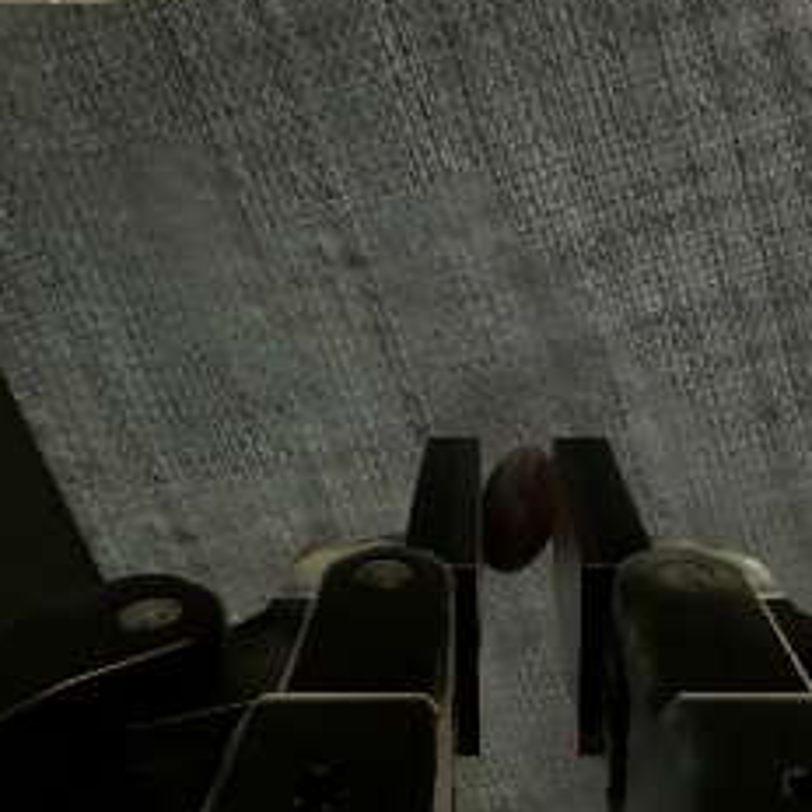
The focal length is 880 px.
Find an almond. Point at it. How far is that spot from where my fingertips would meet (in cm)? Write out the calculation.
Where the fingertips would meet: at (517, 509), depth ≈ 12.1 cm
Almond: at (516, 484), depth ≈ 11.5 cm
Ahead = object depth - fingertip depth = 11.5 - 12.1 = -0.6 cm
Right of the fingertips ≈ 0.0 cm
Down from the fingertips ≈ -0.4 cm
Straight-line distance = √(ahead² + right² + down²) = √((-0.6)² + 0.0² + (-0.4)²) = 0.7 cm
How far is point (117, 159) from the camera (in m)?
0.163
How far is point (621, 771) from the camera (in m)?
0.077
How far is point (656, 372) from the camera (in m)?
0.171
